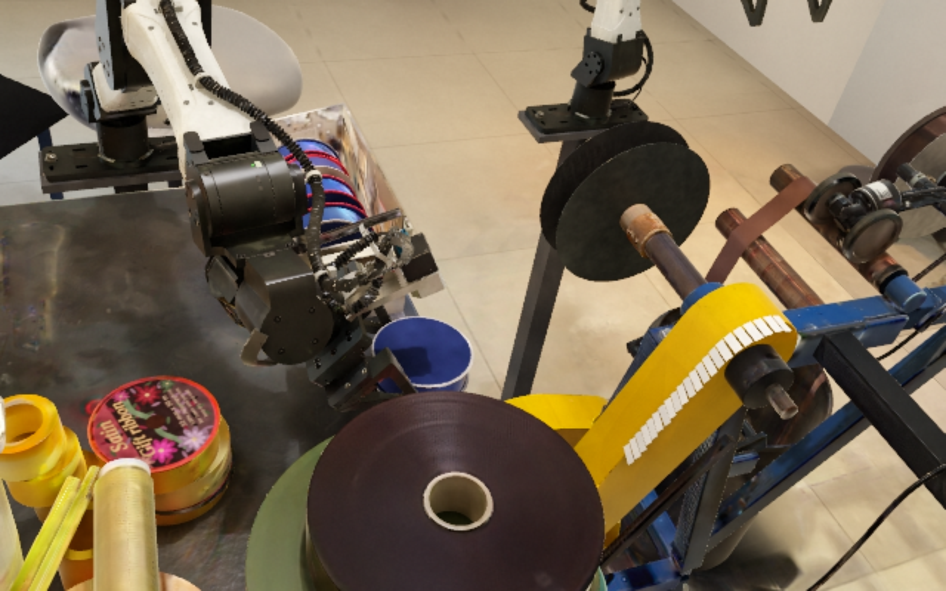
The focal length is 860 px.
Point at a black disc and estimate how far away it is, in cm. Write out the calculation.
Location: (606, 244)
Endpoints: (563, 265), (701, 158)
Size in pixels = √((701 − 563)² + (265 − 158)²) = 175 px
Real size ≈ 21.9 cm
Distance = focal length × real size / size in pixels = 860 × 21.9 / 175 = 107.6 cm
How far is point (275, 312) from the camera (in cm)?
61.5
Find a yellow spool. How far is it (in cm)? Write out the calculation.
Location: (158, 427)
Endpoints: (102, 399), (214, 459)
Size in pixels = √((214 − 102)² + (459 − 399)²) = 127 px
Real size ≈ 10.1 cm
Distance = focal length × real size / size in pixels = 860 × 10.1 / 127 = 68.4 cm
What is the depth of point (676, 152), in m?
1.058
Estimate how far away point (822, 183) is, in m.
1.120
